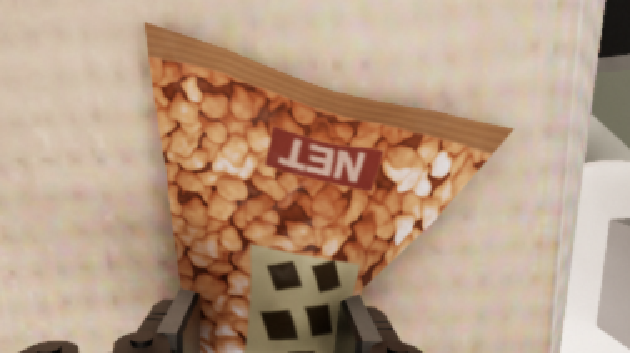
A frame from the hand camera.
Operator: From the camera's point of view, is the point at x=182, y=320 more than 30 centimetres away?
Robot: no
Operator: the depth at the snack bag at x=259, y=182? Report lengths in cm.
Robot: 12.6
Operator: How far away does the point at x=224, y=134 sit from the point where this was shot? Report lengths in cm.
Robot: 13.1
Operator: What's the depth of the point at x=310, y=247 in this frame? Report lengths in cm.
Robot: 12.9
